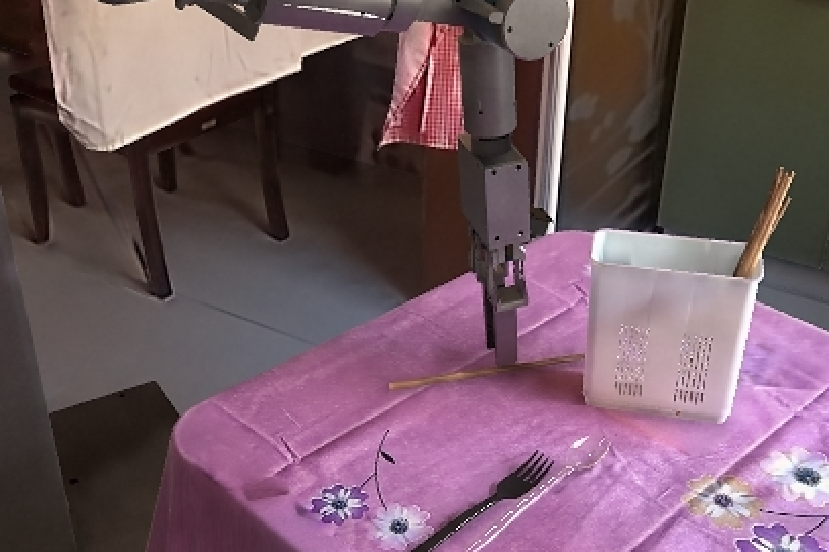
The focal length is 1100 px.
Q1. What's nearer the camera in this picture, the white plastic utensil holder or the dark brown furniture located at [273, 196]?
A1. white plastic utensil holder

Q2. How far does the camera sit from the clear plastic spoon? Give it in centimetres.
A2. 99.9

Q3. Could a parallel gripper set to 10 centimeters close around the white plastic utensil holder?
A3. No.

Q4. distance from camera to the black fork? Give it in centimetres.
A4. 88.7

